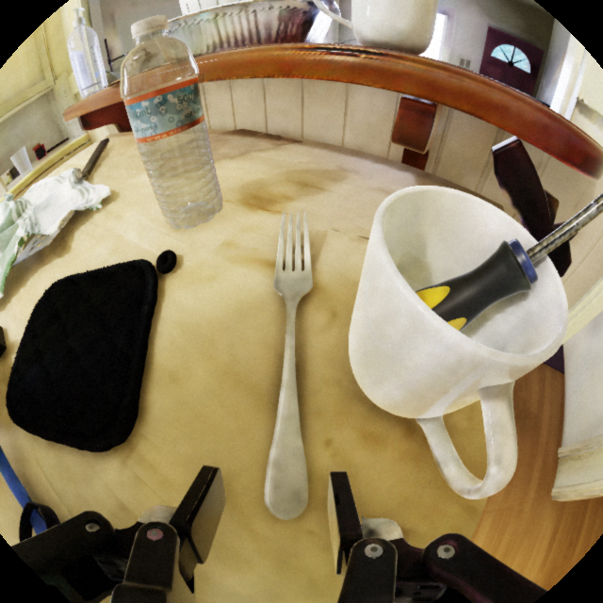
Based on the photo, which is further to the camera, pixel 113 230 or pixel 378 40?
pixel 113 230

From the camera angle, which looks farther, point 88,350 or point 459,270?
point 88,350

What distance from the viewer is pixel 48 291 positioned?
0.590ft

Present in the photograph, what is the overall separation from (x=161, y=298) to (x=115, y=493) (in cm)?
14.7

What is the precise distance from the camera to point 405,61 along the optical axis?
14.0 cm

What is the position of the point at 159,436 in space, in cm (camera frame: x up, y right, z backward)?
(-8.1, -8.5, -12.6)

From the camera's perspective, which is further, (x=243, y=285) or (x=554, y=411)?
(x=554, y=411)

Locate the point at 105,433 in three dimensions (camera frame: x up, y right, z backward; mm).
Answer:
(-80, -119, -113)

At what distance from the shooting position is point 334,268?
201 millimetres

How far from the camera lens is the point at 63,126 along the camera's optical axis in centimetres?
75.1

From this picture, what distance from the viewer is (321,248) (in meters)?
0.215

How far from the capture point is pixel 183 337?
0.544ft

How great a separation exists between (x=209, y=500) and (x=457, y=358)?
90 mm

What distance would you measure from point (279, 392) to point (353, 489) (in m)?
0.070

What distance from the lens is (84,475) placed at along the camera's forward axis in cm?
10.3

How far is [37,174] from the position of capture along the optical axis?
57.2cm

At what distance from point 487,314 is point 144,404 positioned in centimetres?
21.0
